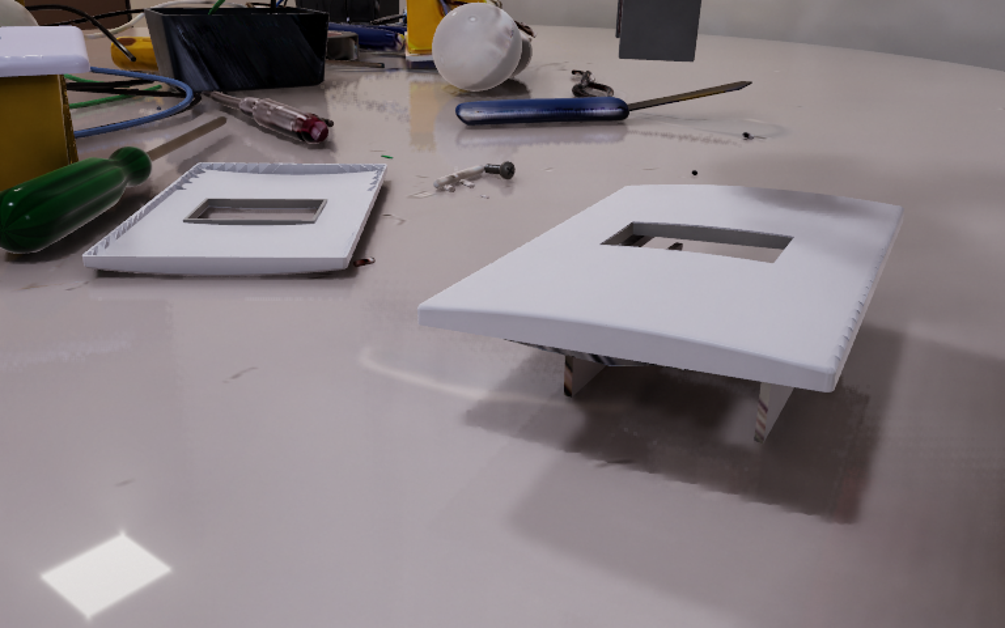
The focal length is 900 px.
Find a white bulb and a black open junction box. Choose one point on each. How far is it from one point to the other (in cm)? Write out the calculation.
White bulb: pixel (495, 54), depth ≈ 56.8 cm
Black open junction box: pixel (199, 63), depth ≈ 56.9 cm
Difference across the image ≈ 18.7 cm
Depth difference = 56.9 - 56.8 = 0.1 cm
Straight-line distance = √(difference across the image² + depth difference²) = √(18.7² + 0.1²) = 18.7 cm
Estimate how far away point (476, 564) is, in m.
0.151
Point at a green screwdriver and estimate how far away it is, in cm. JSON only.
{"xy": [92, 186], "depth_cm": 31.3}
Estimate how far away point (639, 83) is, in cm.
64.4
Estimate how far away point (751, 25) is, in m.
0.964
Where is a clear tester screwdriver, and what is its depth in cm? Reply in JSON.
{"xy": [279, 121], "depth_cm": 45.6}
